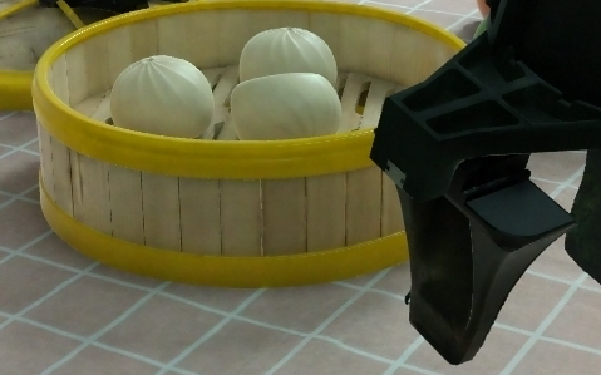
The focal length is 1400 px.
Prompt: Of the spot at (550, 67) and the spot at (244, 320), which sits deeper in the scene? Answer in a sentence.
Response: Between the spot at (550, 67) and the spot at (244, 320), the greater distance from the camera belongs to the spot at (244, 320).

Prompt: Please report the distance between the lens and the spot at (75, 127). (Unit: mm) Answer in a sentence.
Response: The spot at (75, 127) sits 621 millimeters from the camera.

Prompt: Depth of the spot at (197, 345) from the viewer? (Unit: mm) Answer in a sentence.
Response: The estimated depth of the spot at (197, 345) from the camera is 572 millimeters.

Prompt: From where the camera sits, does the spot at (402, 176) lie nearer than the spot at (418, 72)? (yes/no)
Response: Yes.

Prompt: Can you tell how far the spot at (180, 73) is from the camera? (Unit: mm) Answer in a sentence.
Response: The spot at (180, 73) appears at a camera distance of 687 millimeters.

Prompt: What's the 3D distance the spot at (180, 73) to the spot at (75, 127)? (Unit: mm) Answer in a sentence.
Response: The vector from the spot at (180, 73) to the spot at (75, 127) has a length of 83 millimeters.

